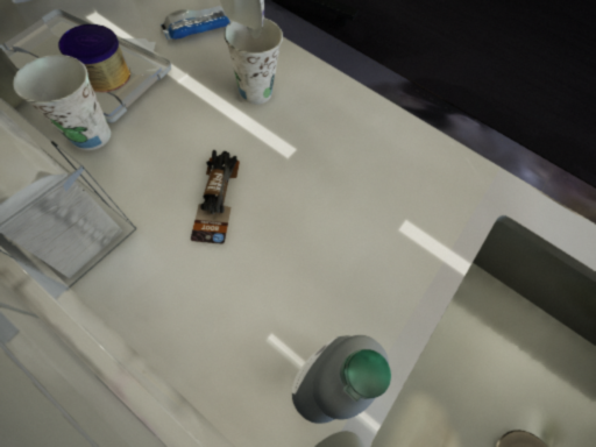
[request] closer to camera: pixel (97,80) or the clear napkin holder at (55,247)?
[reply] the clear napkin holder at (55,247)
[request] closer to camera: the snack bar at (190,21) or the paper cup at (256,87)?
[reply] the paper cup
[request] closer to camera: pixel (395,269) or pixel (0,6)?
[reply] pixel (395,269)
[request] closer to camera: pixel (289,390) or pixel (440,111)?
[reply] pixel (289,390)
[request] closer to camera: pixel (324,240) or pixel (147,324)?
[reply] pixel (147,324)
